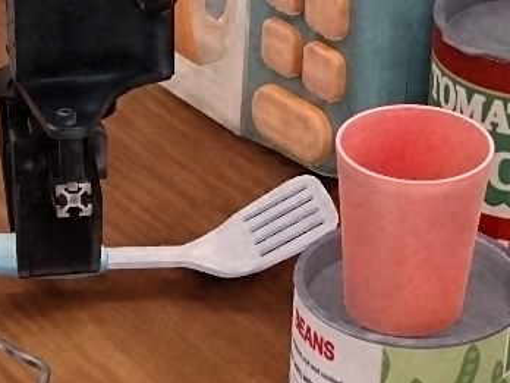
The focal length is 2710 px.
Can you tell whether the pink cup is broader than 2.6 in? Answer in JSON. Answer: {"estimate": false}
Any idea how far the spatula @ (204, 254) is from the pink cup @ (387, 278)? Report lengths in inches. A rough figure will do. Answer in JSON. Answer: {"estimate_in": 5}
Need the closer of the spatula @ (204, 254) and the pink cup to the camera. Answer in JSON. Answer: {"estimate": "pink cup"}
